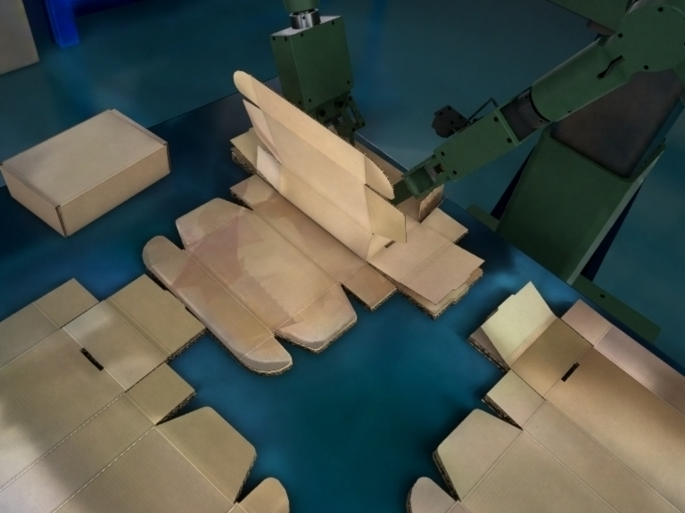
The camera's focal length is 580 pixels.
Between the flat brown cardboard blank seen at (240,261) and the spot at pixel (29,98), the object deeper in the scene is the spot at pixel (29,98).
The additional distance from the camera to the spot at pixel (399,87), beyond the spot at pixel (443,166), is 184 cm.
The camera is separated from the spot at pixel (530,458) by 61 cm.
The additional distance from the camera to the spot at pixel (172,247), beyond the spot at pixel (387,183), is 16 cm.
